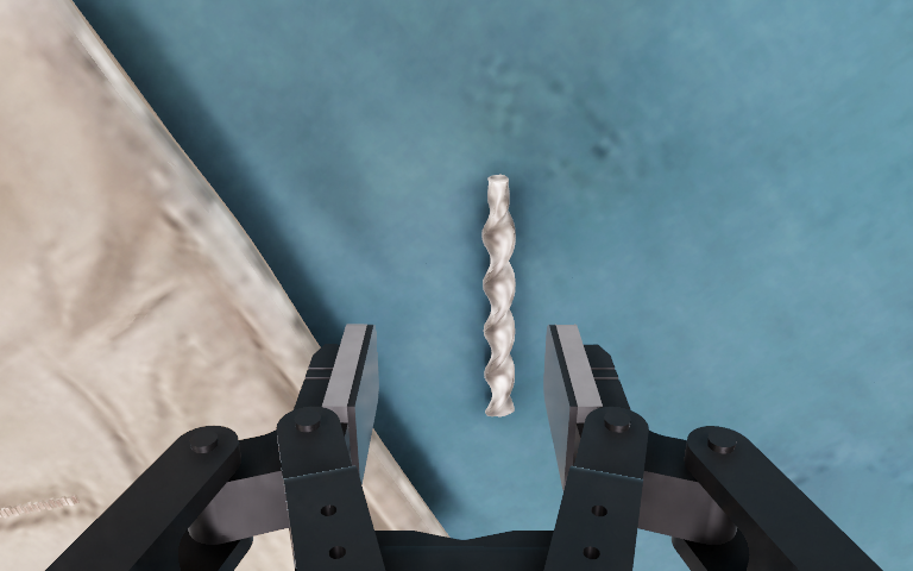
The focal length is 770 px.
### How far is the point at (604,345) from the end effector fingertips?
Around 6.7 cm.

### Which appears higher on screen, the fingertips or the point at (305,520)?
The fingertips.

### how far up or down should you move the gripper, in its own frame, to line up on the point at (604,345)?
Down by 2.1 cm.

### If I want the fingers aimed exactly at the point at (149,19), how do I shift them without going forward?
Left by 7.9 cm / up by 7.5 cm.

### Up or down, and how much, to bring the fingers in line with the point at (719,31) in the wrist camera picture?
Up by 7.2 cm.

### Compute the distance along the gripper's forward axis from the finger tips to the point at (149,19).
Around 4.5 cm.

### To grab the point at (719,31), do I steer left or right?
Right.

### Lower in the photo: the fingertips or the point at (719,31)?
The fingertips.

